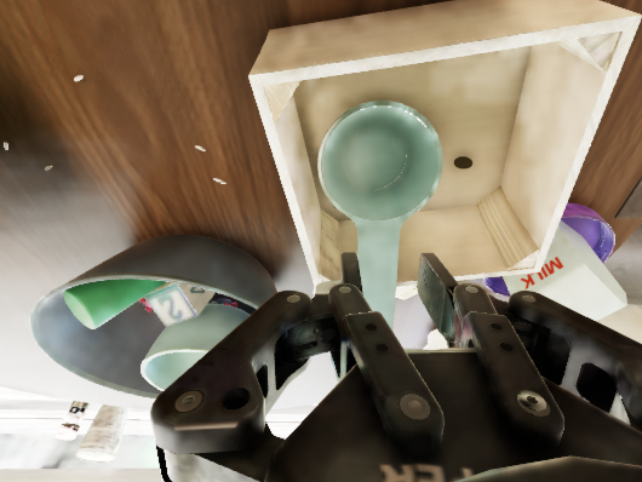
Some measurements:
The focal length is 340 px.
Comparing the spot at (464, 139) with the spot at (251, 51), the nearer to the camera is the spot at (251, 51).
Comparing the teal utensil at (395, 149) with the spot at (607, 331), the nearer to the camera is the spot at (607, 331).
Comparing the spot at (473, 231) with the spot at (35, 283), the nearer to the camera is the spot at (473, 231).
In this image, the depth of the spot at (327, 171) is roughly 0.186 metres.
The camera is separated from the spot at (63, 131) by 0.206 metres.
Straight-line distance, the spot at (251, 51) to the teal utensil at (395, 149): 0.092 metres.
